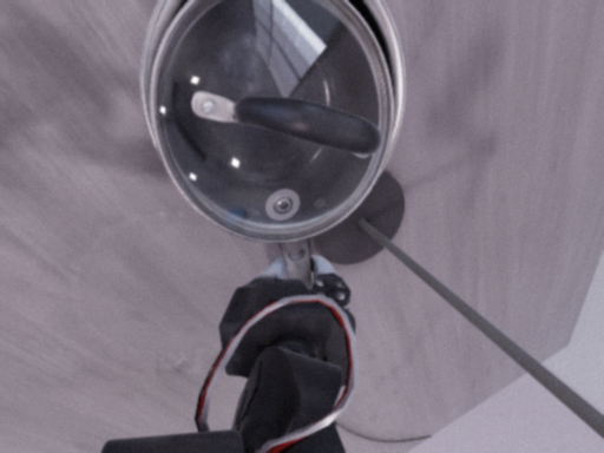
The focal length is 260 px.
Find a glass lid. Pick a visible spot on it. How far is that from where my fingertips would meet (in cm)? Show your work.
Where the fingertips would meet: at (303, 259), depth: about 22.1 cm
Glass lid: at (261, 120), depth: about 10.0 cm
Forward = object depth - fingertip depth = 10.0 - 22.1 = -12.1 cm
Right of the fingertips: about -1.7 cm
Down from the fingertips: about -6.9 cm
Straight-line distance = sqrt(forward^2 + right^2 + down^2) = sqrt((-12.1)^2 + (-1.7)^2 + (-6.9)^2) = 14.0 cm
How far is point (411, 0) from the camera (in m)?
0.222
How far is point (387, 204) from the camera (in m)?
0.292
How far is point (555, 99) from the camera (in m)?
0.327
